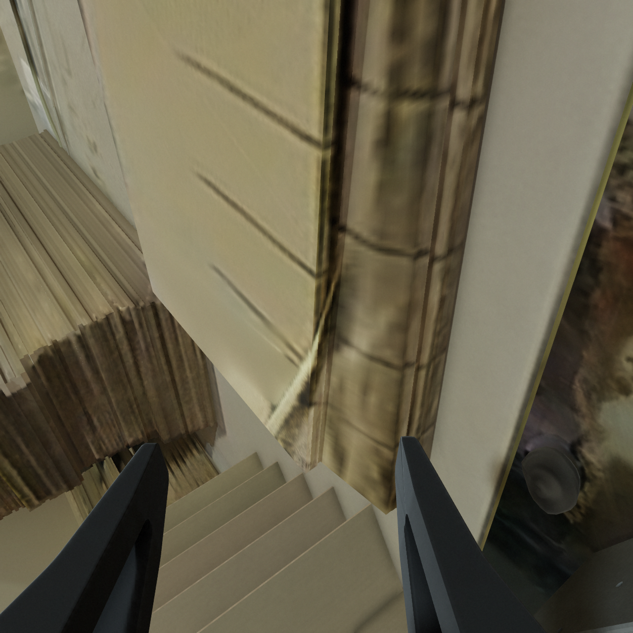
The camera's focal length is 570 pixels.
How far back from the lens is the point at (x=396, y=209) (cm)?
about 18.4 cm
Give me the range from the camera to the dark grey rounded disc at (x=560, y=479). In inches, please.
about 30.6 in
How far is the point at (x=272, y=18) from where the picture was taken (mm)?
about 168 mm
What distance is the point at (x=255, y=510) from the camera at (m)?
about 0.457 m
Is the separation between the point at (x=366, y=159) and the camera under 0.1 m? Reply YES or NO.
NO
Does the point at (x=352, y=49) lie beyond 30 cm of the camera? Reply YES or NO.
NO
